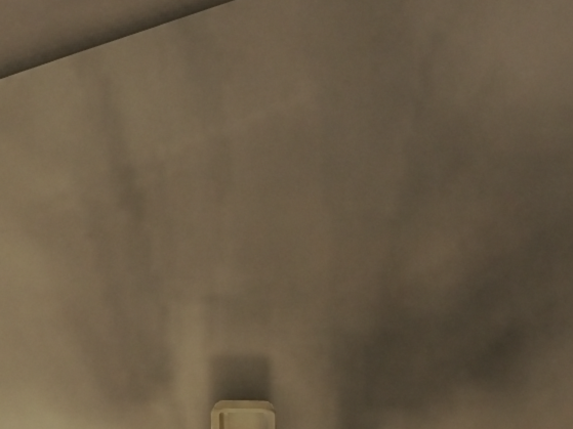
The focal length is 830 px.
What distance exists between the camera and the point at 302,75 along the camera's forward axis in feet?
0.393

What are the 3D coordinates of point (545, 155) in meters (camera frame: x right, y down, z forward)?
(0.040, -0.009, 0.128)

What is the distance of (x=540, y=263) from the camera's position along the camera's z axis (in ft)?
0.454

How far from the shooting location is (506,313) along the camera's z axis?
14.4 cm

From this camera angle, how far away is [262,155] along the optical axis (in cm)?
12.7

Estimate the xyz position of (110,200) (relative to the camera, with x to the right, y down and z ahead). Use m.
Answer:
(-0.028, -0.002, 0.130)

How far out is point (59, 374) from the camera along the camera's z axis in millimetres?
148

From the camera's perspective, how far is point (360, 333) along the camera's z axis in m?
0.145

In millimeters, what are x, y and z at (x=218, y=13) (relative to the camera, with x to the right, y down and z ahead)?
(-9, -28, 114)

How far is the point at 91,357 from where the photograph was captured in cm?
14.7

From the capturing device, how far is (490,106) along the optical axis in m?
0.123

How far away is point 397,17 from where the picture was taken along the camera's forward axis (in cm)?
11.6

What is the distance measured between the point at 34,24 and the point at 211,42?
0.085 ft
